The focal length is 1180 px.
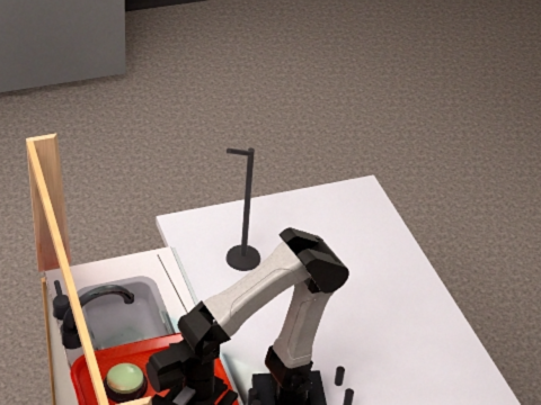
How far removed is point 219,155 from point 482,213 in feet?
3.030

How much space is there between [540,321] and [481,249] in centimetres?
33.8

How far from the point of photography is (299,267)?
80.74 inches

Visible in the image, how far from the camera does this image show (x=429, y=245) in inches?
151.06

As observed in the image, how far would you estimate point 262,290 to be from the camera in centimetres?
205.3

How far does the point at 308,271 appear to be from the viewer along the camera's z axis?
6.739ft

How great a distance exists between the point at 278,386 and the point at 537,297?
1.586m

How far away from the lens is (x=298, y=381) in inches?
89.24

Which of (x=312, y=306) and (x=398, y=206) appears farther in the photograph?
(x=398, y=206)

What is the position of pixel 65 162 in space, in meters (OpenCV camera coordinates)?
(-0.698, -0.136, 4.027)

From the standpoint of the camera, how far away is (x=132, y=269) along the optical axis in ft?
8.630

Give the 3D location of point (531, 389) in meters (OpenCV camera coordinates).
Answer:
(0.752, 0.541, 3.411)

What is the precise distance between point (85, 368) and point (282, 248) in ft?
1.888

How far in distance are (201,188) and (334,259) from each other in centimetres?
190.5

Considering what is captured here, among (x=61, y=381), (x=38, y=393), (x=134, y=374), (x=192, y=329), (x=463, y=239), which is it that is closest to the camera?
(x=192, y=329)

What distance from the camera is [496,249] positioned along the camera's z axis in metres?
3.846

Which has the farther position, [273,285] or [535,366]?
[535,366]

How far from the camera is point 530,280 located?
12.293 feet

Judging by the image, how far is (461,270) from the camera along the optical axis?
3761 millimetres

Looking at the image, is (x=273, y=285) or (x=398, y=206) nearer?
(x=273, y=285)

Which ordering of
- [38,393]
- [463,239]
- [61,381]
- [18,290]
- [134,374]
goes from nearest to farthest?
1. [134,374]
2. [61,381]
3. [38,393]
4. [18,290]
5. [463,239]

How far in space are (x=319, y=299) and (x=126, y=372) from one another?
1.489ft

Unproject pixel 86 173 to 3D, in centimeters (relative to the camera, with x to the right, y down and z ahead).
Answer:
(-62.3, -9.7, 399.0)
